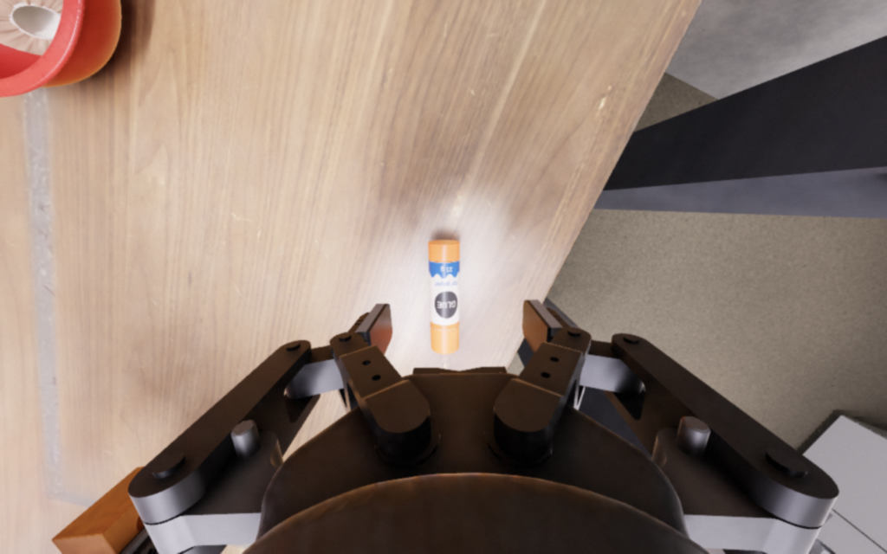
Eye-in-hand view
Q1. Left of the end effector or right of it, where's the glue stick at column 438, row 271?
A1. left

Q2. Left of the end effector or right of it, where's pixel column 325, row 394?
A2. left

Q3. Left of the end effector or right of it, where's pixel column 148, row 40?
A3. left

Q4. Left of the end effector or right of it, where's pixel column 178, row 403?
A4. left

Q5. Determine, in the wrist camera frame, whether the TCP must shift up or down to point straight at pixel column 148, row 40.
A5. up

Q6. In the direction the fingers point, how far is the glue stick at column 438, row 271 ahead of the jaws in metres? Round it. Digits only.
A6. 0.07

Q7. If we only count the gripper's forward direction, how far is pixel column 325, row 394 from the fingertips in metres? Round it. Digits only.
A7. 0.10

Q8. How far should the end effector advance along its axis to be level with pixel column 178, row 403 in metres? Round it. Digits only.
A8. 0.09

